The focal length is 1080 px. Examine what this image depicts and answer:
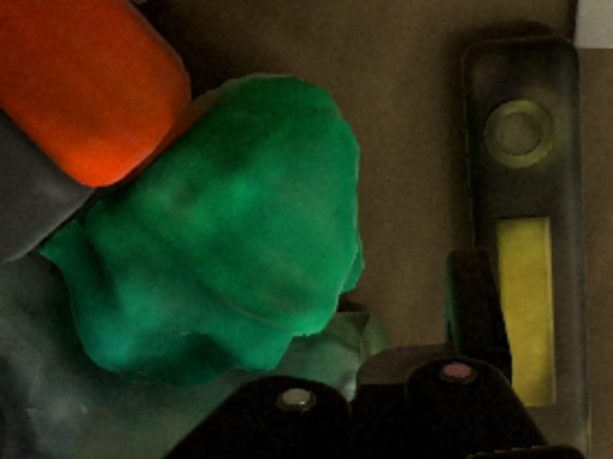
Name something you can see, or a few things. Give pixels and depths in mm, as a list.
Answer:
- orange rounded block [42,128]: 193 mm

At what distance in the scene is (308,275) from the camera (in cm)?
21.8

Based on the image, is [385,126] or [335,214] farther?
[385,126]

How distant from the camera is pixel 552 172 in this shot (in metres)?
0.233

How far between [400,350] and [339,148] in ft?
0.250

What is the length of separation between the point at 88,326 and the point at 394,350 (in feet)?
0.330

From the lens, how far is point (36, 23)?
0.616 ft

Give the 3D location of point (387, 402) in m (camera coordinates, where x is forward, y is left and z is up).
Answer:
(0.129, -0.010, -0.021)

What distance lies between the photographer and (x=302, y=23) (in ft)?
0.776

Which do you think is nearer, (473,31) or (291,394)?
(291,394)

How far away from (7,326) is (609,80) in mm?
140

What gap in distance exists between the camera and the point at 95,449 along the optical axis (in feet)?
0.716

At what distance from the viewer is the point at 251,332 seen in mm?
228

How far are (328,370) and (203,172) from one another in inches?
2.08

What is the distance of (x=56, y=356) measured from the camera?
237 millimetres

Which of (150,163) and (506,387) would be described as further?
(150,163)

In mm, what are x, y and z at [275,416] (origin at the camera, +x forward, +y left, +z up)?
(115, 3, -20)

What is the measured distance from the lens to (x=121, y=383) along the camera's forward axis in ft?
0.799
